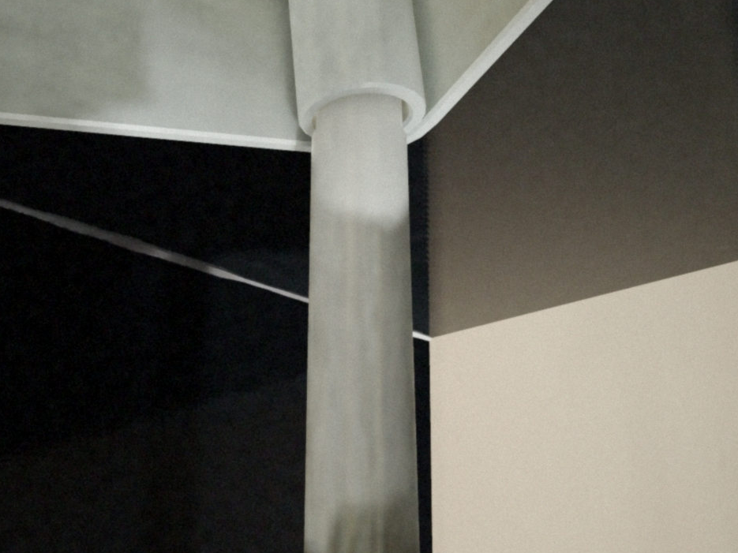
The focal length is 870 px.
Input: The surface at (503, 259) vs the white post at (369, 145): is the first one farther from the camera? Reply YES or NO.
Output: YES
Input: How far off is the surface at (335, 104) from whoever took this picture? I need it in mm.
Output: About 126 mm
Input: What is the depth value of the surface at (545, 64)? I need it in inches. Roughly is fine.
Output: About 7 in
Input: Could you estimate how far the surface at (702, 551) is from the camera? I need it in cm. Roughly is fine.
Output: About 52 cm
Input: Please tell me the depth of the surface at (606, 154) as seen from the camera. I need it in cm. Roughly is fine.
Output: About 22 cm
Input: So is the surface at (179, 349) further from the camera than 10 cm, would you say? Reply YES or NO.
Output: YES
